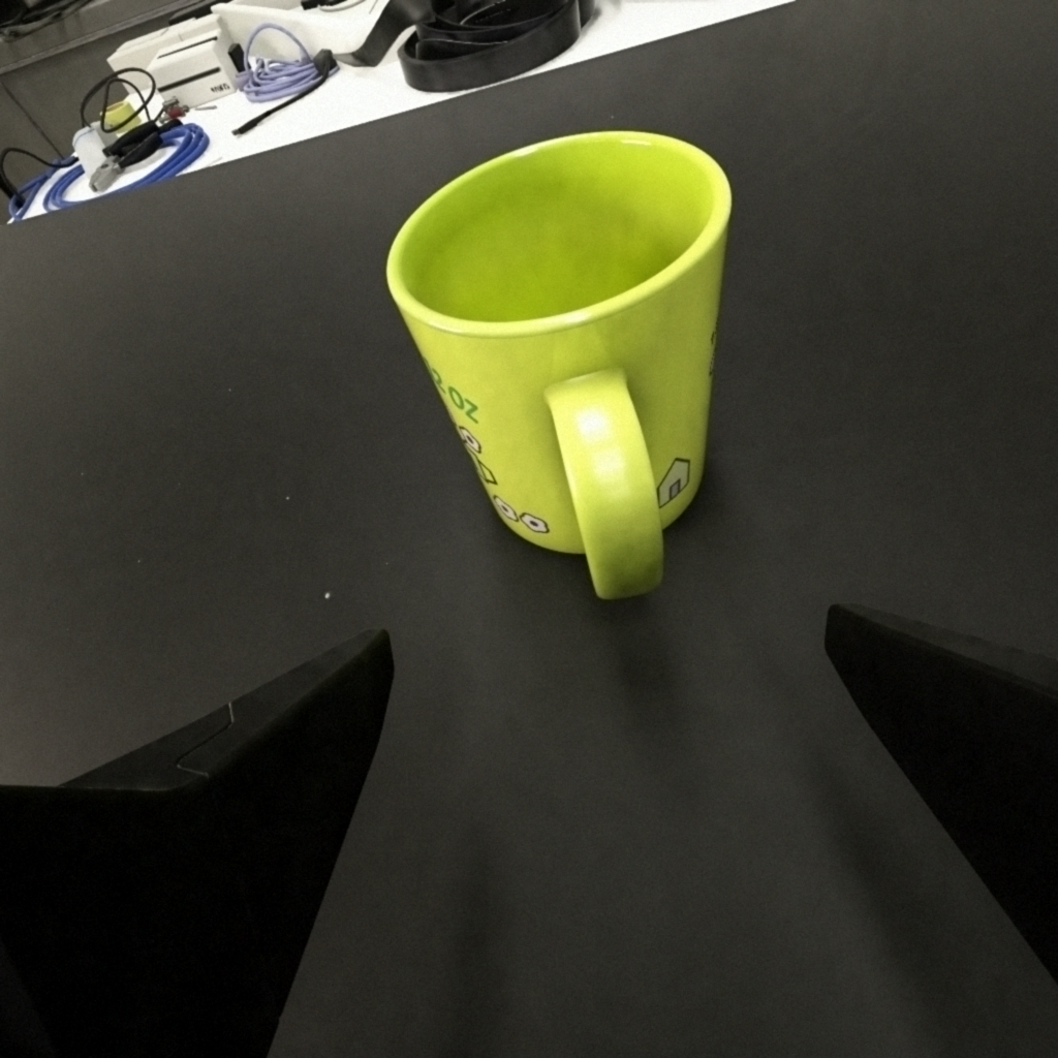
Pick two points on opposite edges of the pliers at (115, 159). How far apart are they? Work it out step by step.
Real span: about 10.6 cm
Opposite edges: (90, 177), (160, 129)
Span in pixels = sqrt((160 - 90)^2 + (177 - 129)^2) = 85 px
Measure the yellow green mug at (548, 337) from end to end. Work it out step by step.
Real span: about 12.1 cm
Opposite edges: (527, 540), (569, 136)
Span in pixels = sqrt((569 - 527)^2 + (540 - 136)^2) = 406 px
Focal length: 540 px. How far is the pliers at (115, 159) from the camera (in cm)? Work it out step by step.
Depth = focal length * real span / span in pixels = 540 * 10.6 / 85 = 67.3 cm
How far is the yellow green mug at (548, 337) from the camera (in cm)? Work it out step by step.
Depth = focal length * real span / span in pixels = 540 * 12.1 / 406 = 16.1 cm
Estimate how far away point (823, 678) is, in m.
0.151
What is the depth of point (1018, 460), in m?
0.174
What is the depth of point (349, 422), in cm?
25.8
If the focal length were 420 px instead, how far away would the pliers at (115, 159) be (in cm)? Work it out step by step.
Depth = focal length * real span / span in pixels = 420 * 10.6 / 85 = 52.4 cm
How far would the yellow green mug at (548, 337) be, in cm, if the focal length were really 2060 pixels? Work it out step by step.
Depth = focal length * real span / span in pixels = 2060 * 12.1 / 406 = 61.4 cm
